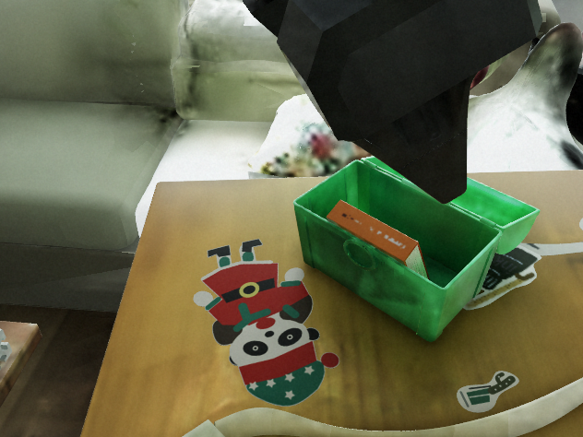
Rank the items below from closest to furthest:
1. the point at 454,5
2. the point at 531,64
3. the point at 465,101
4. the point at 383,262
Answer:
1. the point at 454,5
2. the point at 465,101
3. the point at 383,262
4. the point at 531,64

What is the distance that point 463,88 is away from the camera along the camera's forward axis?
18.4 centimetres

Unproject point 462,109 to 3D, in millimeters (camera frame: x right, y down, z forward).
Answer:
(55, -35, 193)

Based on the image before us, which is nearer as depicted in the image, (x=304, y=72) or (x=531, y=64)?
(x=304, y=72)

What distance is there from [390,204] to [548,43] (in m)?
0.97

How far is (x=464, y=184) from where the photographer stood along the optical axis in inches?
8.86

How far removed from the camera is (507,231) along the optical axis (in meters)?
0.45

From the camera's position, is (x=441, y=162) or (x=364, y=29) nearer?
(x=364, y=29)

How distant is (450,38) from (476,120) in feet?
4.33

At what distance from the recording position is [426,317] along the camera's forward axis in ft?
1.38

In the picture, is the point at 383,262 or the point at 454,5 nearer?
the point at 454,5

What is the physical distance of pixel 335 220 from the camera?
17.36 inches

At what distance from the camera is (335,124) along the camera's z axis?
0.500ft

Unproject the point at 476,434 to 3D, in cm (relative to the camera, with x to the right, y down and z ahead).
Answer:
(11.2, 13.1, 37.1)

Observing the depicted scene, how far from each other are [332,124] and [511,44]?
0.160 ft

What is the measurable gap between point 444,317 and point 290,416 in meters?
0.13

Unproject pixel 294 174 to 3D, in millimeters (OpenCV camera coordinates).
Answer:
(9, -102, 1437)

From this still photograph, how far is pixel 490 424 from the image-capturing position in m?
0.37

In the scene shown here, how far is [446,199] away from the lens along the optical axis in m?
0.23

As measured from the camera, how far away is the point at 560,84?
1.28 metres

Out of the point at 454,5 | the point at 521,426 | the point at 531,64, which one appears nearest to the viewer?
the point at 454,5

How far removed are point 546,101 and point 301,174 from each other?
22.37 inches

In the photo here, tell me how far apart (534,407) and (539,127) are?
0.96 m
